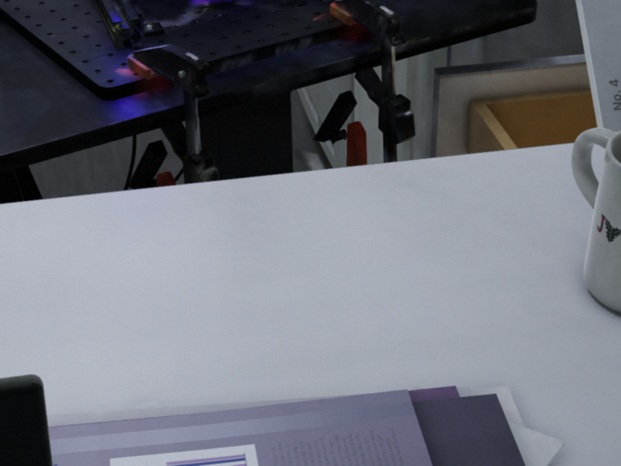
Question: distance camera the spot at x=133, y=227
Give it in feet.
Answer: Approximately 3.6 ft.

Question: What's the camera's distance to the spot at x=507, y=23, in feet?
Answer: I'd say 4.7 ft.

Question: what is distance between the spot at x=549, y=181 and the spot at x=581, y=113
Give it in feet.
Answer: Best guess: 1.1 ft.

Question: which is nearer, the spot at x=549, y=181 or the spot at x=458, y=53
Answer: It looks like the spot at x=549, y=181 is nearer.

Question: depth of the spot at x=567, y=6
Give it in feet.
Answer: About 6.8 ft.

